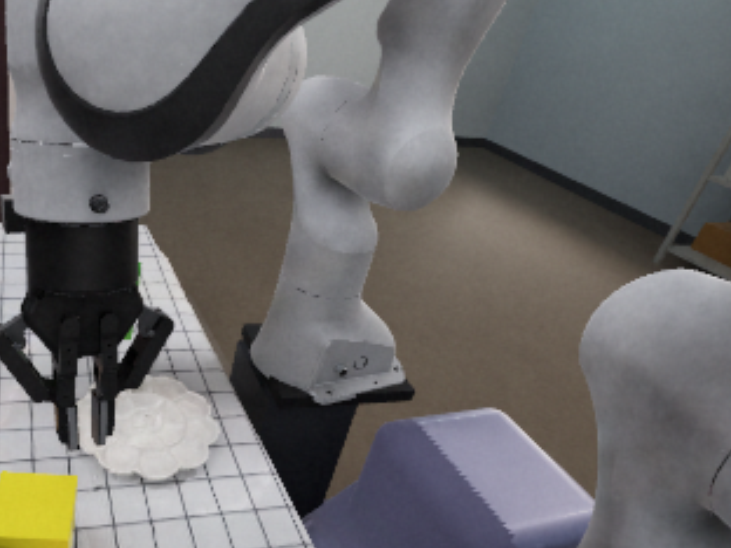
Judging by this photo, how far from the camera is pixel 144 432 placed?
2.185 feet

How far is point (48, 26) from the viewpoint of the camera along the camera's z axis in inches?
8.56

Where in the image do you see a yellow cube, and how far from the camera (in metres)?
[31, 511], 0.468 metres

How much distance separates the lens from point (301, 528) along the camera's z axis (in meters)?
0.650

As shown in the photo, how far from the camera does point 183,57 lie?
221 millimetres

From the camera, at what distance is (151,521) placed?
585 mm

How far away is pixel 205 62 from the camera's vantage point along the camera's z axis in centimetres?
22.5

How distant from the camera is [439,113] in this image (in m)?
0.682

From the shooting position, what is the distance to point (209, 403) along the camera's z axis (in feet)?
2.511
